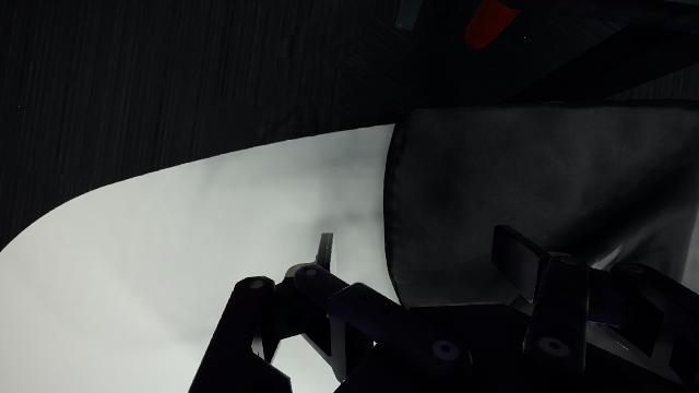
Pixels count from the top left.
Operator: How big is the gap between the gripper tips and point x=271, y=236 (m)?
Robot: Around 0.091 meters, I'd say.
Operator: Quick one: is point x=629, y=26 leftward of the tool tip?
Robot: nope
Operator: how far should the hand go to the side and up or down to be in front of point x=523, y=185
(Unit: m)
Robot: It needs 0.083 meters to the right and 0.019 meters up.
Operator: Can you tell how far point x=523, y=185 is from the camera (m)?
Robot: The depth is 0.203 meters.
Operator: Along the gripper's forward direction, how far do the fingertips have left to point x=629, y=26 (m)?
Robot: Around 0.245 meters to go.
